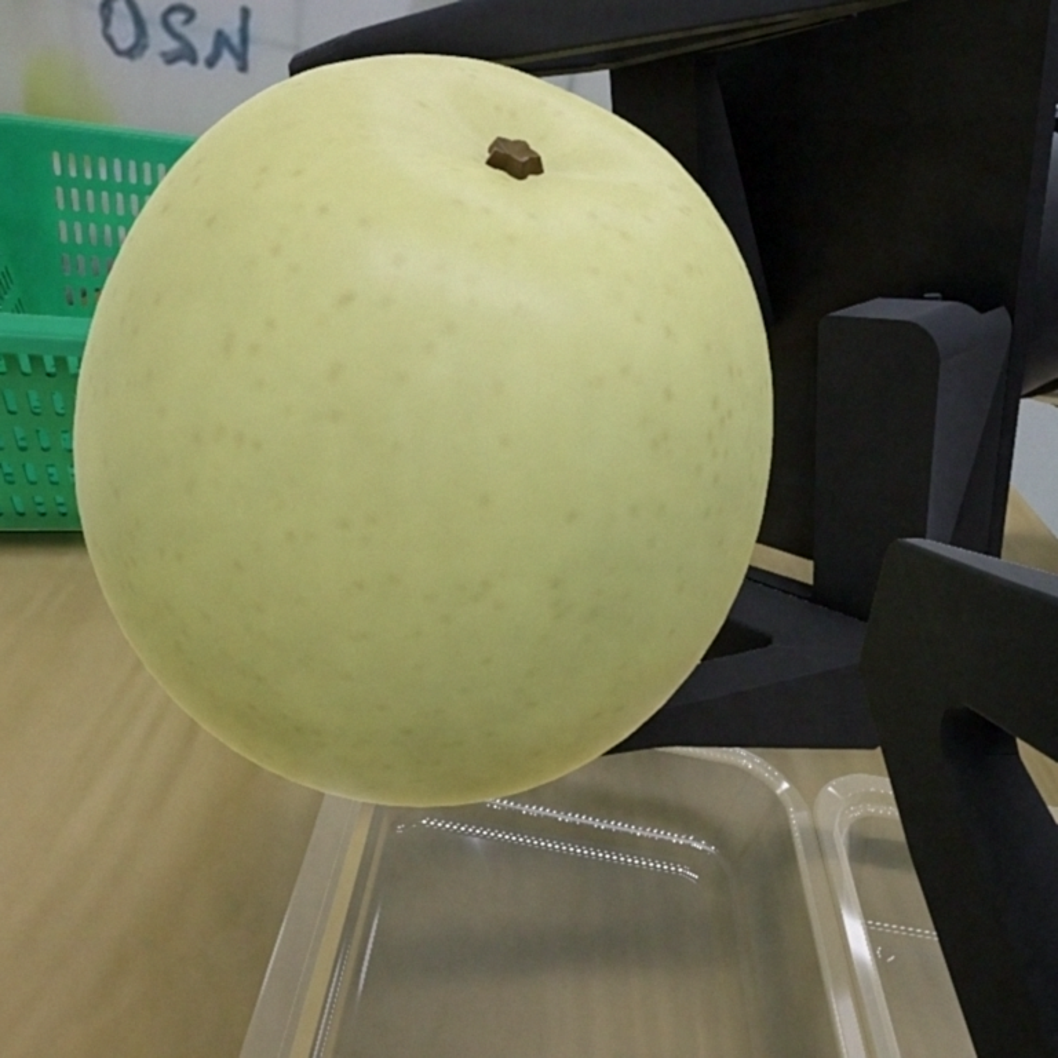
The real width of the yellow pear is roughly 6.0 centimeters.
